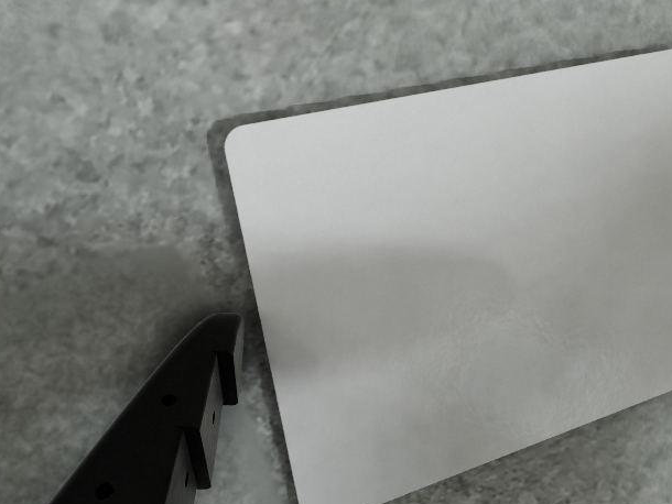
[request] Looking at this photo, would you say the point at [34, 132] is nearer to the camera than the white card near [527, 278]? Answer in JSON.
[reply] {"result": true}
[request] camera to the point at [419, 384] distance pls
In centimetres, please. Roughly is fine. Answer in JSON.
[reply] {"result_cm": 8}
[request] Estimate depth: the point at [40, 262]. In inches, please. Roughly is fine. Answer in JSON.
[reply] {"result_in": 2}
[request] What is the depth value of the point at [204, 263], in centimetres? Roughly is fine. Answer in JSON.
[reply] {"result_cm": 7}
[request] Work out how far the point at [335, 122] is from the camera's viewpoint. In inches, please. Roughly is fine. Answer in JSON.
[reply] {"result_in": 3}
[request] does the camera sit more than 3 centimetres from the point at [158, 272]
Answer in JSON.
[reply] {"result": true}
